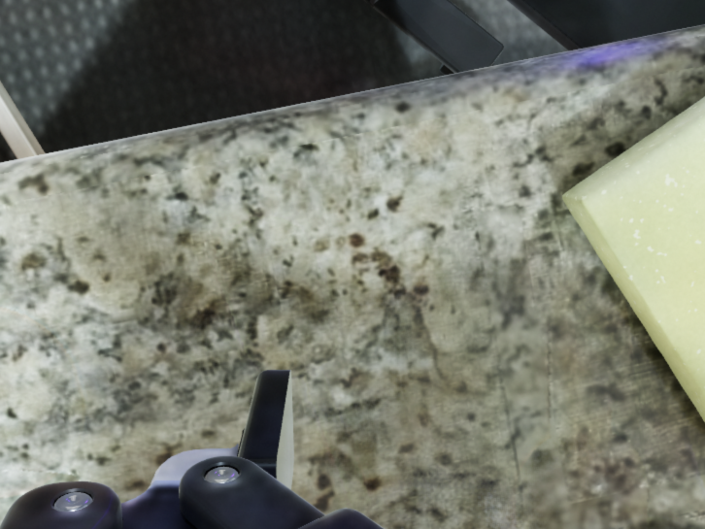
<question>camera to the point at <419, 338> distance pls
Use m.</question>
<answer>0.279 meters</answer>
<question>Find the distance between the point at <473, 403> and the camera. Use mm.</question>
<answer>284 millimeters</answer>
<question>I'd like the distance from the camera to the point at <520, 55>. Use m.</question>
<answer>1.226 meters</answer>
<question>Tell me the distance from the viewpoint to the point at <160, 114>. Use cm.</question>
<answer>120.4 centimeters</answer>
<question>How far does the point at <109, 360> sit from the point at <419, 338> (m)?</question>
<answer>0.109 meters</answer>
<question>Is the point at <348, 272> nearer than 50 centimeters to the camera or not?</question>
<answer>yep</answer>
